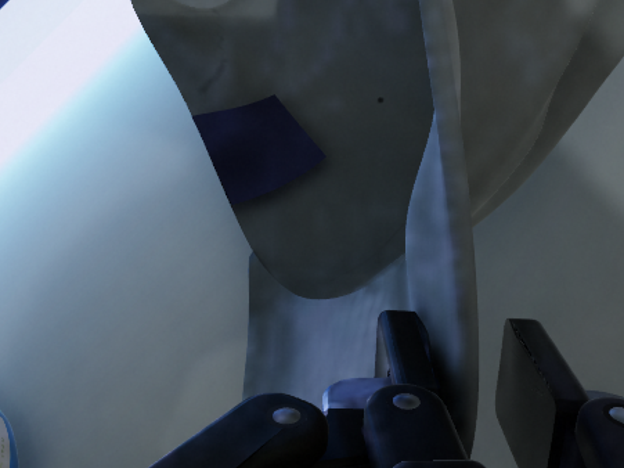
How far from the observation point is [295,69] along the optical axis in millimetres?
360

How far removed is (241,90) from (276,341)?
0.14 m

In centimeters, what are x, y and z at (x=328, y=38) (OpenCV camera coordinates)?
(0.7, -8.5, 35.5)

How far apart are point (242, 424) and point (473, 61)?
0.11 m

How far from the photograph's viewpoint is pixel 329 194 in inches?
13.27

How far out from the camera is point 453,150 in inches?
4.89

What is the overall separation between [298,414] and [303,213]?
8.38 inches

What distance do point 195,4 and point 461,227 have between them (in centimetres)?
25.9

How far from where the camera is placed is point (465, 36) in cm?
18.8

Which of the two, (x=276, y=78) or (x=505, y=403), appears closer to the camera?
(x=505, y=403)

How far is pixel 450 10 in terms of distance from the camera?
0.463 ft

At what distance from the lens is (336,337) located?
236 millimetres

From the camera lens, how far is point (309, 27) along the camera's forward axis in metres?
0.36

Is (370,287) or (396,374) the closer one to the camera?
(396,374)

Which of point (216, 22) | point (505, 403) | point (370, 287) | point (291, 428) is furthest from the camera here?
point (216, 22)

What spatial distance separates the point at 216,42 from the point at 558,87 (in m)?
0.18

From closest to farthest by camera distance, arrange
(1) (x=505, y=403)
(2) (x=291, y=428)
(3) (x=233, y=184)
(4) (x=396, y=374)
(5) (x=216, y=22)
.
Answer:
1. (2) (x=291, y=428)
2. (4) (x=396, y=374)
3. (1) (x=505, y=403)
4. (3) (x=233, y=184)
5. (5) (x=216, y=22)

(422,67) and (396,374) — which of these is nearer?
(396,374)

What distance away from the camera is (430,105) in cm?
34.0

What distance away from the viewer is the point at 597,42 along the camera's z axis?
229 mm

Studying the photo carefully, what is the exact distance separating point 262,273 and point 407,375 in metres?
0.16

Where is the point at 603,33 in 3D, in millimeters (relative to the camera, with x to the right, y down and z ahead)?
(80, -55, 229)

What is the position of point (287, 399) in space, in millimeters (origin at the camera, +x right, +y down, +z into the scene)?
(-4, 25, 124)
